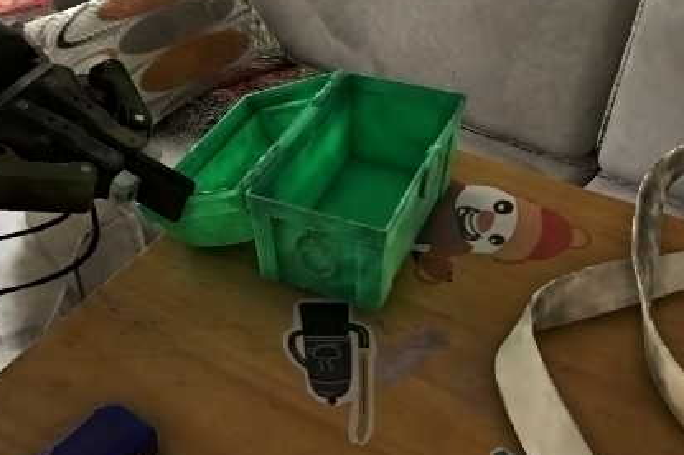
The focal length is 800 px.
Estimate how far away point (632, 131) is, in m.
1.27
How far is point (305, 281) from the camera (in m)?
0.43
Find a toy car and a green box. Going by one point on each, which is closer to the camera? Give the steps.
Toy car: pixel (106, 445), depth ≈ 33.9 cm
Green box: pixel (350, 201), depth ≈ 49.0 cm
Compare the depths: 33.9 < 49.0
Closer to the camera: toy car
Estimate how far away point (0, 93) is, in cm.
44.1
